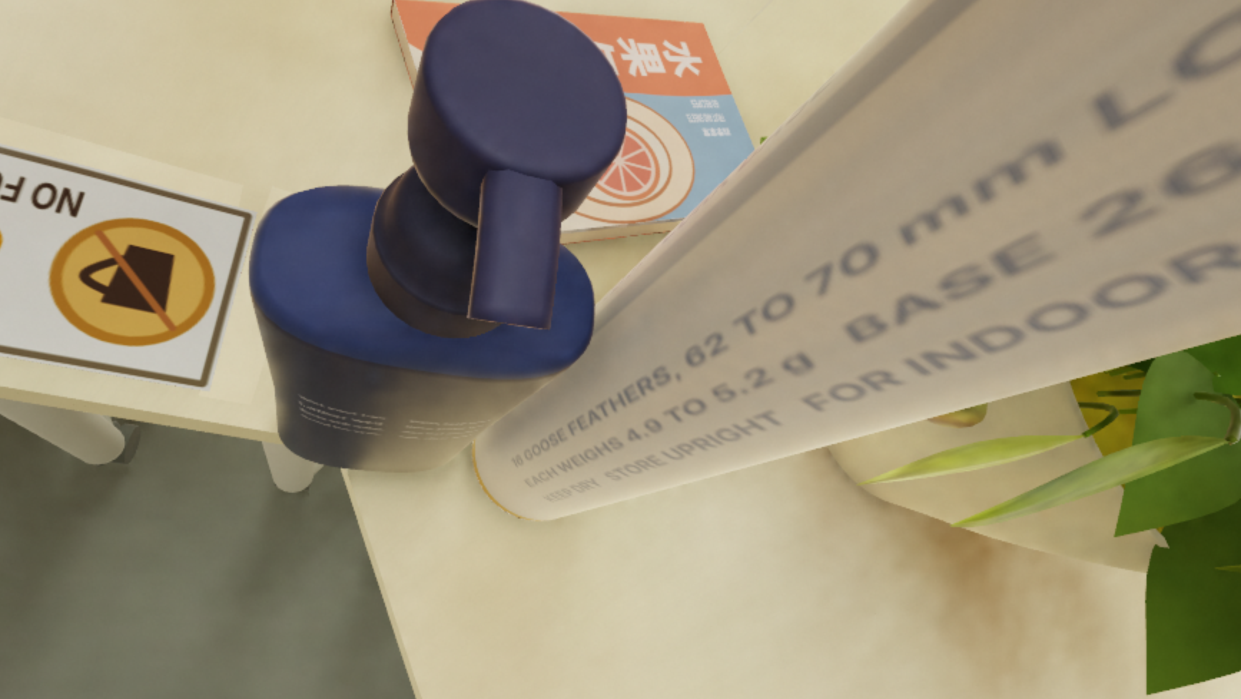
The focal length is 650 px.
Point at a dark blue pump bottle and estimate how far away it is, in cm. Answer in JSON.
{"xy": [327, 320], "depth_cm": 13.7}
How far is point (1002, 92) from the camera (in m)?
0.075
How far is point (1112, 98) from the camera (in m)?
0.066
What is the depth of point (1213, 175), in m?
0.064
